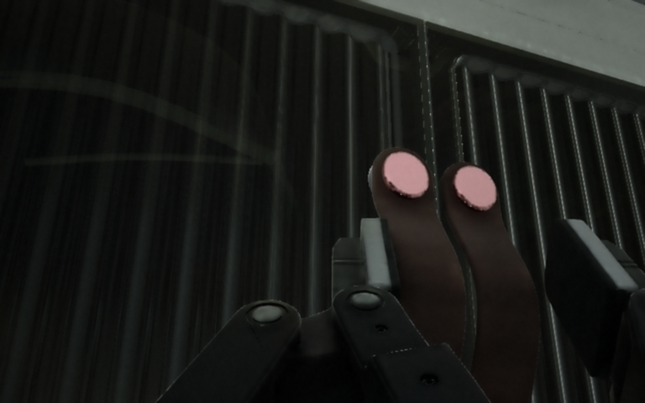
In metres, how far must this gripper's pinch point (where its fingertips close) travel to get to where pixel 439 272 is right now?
0.008

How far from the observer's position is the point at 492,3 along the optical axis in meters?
0.24

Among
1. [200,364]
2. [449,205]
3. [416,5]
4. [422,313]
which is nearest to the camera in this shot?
[200,364]

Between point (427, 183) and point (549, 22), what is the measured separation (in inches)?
4.16

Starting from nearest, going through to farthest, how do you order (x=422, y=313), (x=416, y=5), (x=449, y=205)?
1. (x=422, y=313)
2. (x=449, y=205)
3. (x=416, y=5)

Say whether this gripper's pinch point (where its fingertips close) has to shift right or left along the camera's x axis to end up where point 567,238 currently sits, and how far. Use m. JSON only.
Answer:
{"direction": "right", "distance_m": 0.021}

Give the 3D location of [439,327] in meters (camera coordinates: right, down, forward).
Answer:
(0.030, 0.032, 0.164)

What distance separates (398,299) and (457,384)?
0.131 ft

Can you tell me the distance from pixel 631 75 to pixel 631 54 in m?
0.01

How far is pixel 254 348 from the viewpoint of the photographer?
0.11 meters

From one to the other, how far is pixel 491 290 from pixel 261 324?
0.269ft

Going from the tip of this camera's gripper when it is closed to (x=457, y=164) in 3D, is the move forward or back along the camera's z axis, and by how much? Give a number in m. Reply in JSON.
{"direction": "forward", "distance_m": 0.036}

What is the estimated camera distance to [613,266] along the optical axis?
135 mm

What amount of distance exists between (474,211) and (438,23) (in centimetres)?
7.3

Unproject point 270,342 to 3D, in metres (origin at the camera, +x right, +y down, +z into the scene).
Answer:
(-0.009, 0.023, 0.107)

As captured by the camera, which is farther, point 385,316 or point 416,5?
point 416,5

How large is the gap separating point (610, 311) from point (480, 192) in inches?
2.90

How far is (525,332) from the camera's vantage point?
173mm

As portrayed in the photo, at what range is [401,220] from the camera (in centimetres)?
18.1

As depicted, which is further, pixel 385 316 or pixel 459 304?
pixel 459 304

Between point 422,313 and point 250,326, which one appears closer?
point 250,326

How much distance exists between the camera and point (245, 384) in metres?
0.10

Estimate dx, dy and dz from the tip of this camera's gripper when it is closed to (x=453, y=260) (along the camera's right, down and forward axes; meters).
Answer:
(-0.001, 0.002, 0.007)

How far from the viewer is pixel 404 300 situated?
6.37 inches

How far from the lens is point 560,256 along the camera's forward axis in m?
0.15

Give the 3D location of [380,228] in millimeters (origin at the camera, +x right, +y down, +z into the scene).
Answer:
(14, 6, 153)

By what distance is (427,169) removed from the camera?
0.20 meters
